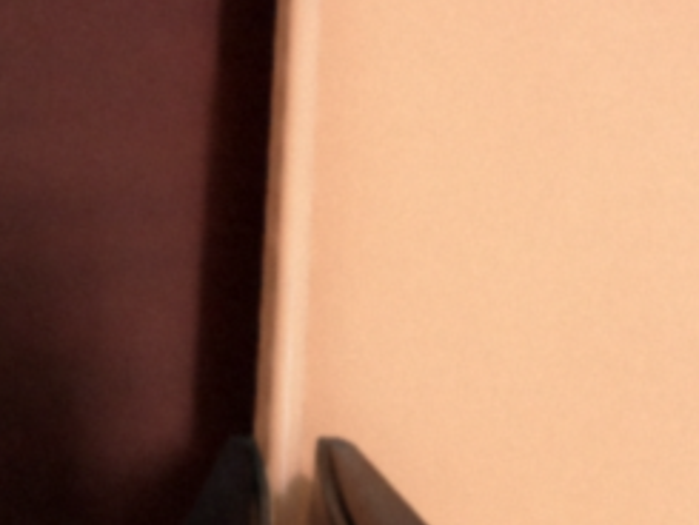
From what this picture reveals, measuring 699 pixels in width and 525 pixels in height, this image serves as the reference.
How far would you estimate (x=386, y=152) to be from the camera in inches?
4.65

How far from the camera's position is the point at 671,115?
186 mm

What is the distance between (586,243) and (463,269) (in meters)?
0.04

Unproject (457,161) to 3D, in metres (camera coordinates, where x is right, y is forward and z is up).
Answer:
(0.016, 0.130, 0.015)

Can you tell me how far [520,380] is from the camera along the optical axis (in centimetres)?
12.8

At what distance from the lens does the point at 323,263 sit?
10.4 cm

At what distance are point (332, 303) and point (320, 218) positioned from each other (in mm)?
12

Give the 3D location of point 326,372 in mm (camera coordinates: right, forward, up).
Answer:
(-4, 99, -15)

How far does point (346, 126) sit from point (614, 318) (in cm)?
7.1

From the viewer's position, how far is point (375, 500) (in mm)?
66

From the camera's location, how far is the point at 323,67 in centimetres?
11.3

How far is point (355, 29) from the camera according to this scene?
120 mm

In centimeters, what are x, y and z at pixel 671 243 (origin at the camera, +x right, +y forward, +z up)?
(6.6, 17.4, 0.2)

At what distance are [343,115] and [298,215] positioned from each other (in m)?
0.03

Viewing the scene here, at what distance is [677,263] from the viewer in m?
0.17

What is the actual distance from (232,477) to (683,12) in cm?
17.6

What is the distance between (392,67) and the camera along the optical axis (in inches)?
4.87
